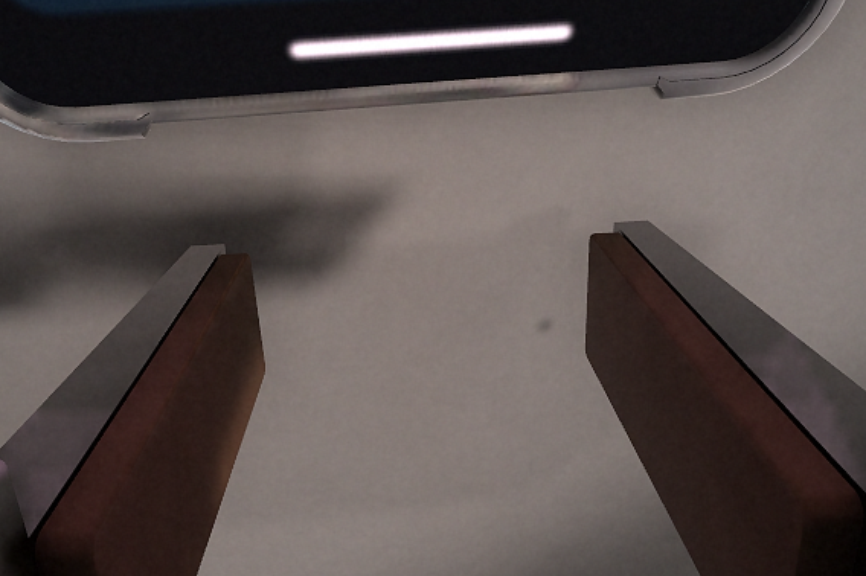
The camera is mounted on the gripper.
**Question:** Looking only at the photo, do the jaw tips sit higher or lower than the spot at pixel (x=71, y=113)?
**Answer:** The jaw tips are lower in the photo.

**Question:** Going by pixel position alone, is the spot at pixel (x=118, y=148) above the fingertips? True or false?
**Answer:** True.

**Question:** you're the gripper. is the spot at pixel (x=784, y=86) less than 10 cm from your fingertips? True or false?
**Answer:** true

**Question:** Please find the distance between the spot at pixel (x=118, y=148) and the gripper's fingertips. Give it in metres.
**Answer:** About 0.04 m straight-line.

